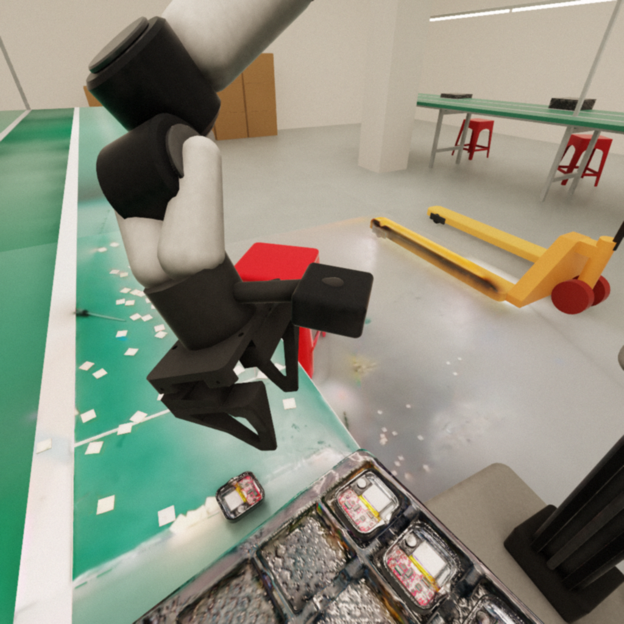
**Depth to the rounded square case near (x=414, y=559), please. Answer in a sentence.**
The rounded square case near (x=414, y=559) sits about 0.228 m away.

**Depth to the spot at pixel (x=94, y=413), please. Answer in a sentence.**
The spot at pixel (x=94, y=413) sits about 0.444 m away.

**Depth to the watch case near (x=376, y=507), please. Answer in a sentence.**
The watch case near (x=376, y=507) sits about 0.257 m away.

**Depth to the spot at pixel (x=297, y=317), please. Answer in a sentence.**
The spot at pixel (x=297, y=317) sits about 0.193 m away.

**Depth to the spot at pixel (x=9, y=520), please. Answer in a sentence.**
The spot at pixel (x=9, y=520) sits about 0.344 m away.

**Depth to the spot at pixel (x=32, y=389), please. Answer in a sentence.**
The spot at pixel (x=32, y=389) sits about 0.481 m away.

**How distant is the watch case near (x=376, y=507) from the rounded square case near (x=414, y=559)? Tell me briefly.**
approx 0.039 m

